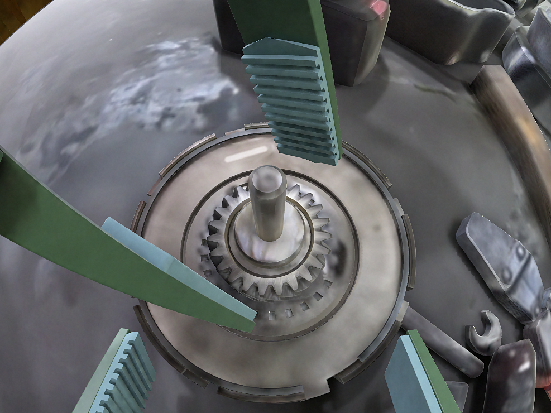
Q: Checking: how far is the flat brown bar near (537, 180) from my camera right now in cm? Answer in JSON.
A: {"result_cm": 15.8}
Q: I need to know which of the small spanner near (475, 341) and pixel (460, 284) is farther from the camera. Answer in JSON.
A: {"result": "pixel (460, 284)"}
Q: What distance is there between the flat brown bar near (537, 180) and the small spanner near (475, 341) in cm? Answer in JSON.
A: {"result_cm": 13.0}
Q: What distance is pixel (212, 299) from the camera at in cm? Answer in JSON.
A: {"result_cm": 6.1}
